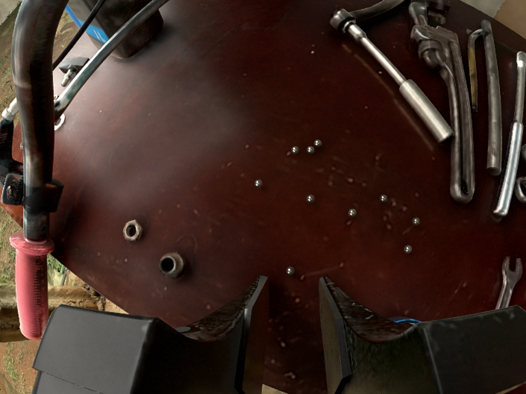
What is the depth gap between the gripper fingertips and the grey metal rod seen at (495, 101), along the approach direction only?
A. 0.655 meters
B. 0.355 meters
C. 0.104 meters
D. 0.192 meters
C. 0.104 meters
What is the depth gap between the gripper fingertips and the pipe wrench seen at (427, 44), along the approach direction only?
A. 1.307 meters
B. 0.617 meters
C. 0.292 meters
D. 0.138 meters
D. 0.138 meters
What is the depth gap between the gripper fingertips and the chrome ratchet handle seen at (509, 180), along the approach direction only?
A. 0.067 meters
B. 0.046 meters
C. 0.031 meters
B. 0.046 meters
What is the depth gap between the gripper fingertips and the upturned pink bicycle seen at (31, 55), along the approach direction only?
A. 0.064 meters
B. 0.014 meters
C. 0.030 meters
B. 0.014 meters
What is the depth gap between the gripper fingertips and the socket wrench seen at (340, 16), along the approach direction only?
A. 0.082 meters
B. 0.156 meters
B. 0.156 meters
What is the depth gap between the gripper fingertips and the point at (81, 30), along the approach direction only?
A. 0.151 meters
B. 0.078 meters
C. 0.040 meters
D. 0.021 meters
B. 0.078 meters
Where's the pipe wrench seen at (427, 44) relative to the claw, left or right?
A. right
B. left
A. right
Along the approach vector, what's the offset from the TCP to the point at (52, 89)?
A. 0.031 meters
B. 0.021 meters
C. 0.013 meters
A. 0.031 meters
